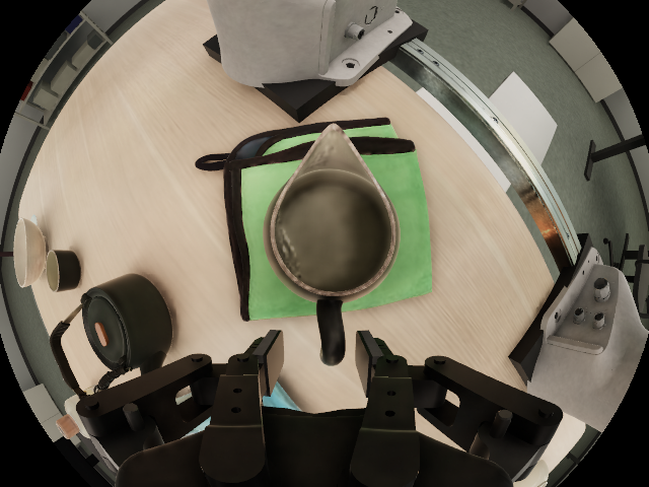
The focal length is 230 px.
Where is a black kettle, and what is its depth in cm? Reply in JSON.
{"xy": [123, 291], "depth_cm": 14.1}
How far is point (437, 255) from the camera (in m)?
0.19
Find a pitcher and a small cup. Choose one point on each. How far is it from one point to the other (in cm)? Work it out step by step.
Pitcher: pixel (323, 213), depth ≈ 17.2 cm
Small cup: pixel (70, 276), depth ≈ 16.7 cm
Difference across the image ≈ 33.5 cm
Depth difference = 17.2 - 16.7 = 0.5 cm
Distance = √(difference across the image² + depth difference²) = √(33.5² + 0.5²) = 33.5 cm
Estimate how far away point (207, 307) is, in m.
0.19
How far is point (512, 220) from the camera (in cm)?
18.8
